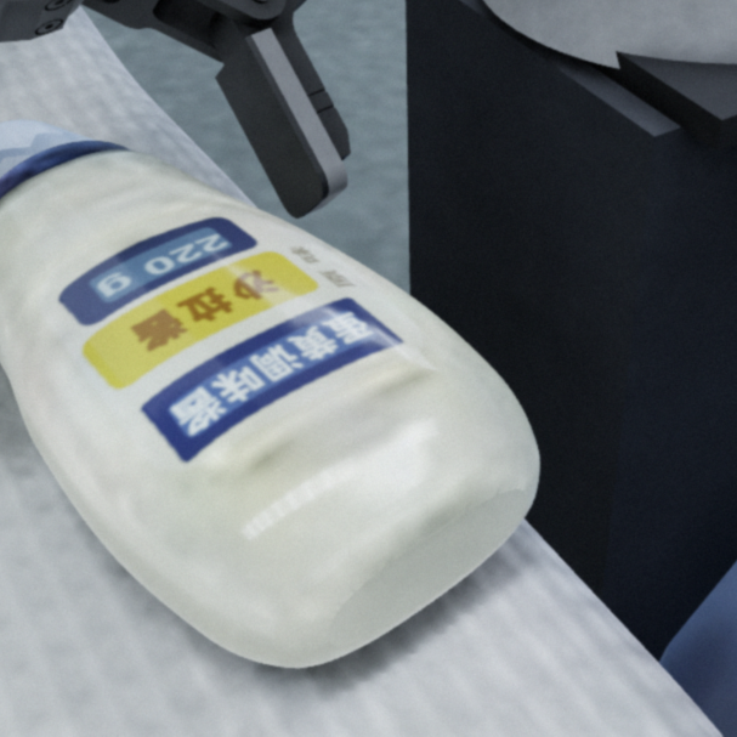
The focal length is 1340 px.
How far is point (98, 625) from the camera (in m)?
0.244
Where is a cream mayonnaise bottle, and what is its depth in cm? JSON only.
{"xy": [279, 492], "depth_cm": 21.2}
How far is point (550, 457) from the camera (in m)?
0.499
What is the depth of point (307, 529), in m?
0.210
